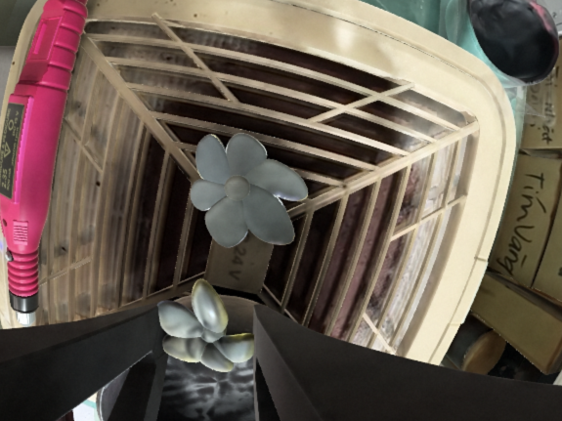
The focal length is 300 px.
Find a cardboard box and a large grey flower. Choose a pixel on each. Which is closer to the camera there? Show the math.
Cardboard box: at (534, 232), depth ~ 14.8 cm
Large grey flower: at (241, 179), depth ~ 9.4 cm
Depths: 9.4 < 14.8
Answer: large grey flower
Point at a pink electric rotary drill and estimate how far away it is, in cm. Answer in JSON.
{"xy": [26, 186], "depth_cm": 8.6}
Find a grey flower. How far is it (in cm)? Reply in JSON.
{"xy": [206, 307], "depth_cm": 6.7}
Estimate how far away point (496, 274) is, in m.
0.185
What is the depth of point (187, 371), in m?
0.111
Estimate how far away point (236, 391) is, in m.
0.112
